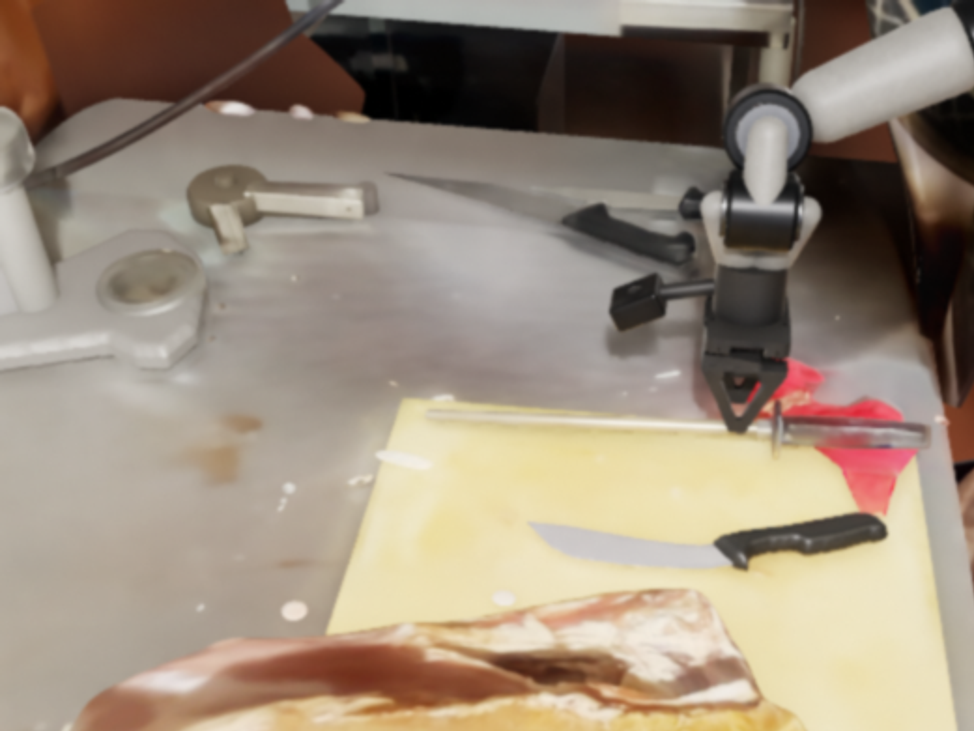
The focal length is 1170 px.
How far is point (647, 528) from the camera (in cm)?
92.3
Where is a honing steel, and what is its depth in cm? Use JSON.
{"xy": [812, 425], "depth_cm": 96.5}
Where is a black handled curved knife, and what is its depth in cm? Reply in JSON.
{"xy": [853, 533], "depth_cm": 89.7}
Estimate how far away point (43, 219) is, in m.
1.28
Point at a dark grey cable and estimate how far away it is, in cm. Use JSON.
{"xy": [275, 45], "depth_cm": 133.0}
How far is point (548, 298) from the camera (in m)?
1.19
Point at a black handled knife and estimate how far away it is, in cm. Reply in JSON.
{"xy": [681, 253], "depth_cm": 121.9}
